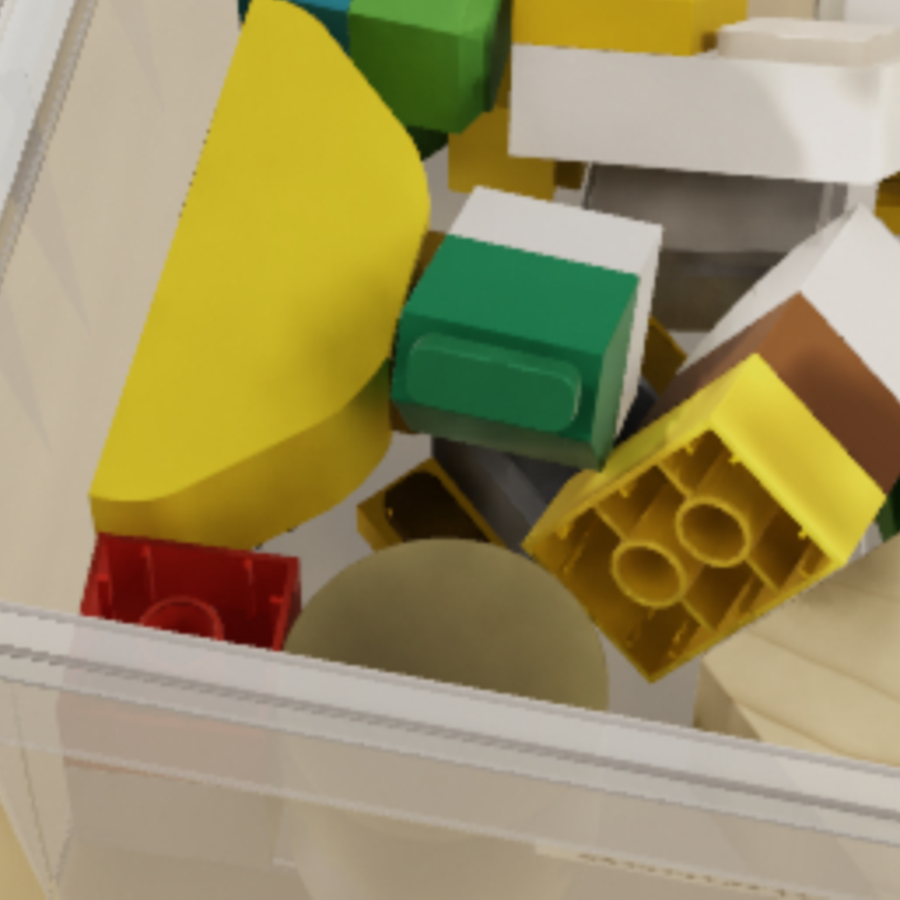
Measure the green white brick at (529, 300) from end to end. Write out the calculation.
Physical span: about 4.3 cm
Opposite edges: (497, 451), (551, 203)
Apparent span = sqrt((551 - 497)^2 + (451 - 203)^2) = 254 px
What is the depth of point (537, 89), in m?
0.641
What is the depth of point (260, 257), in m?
0.608
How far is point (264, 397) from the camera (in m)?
0.595
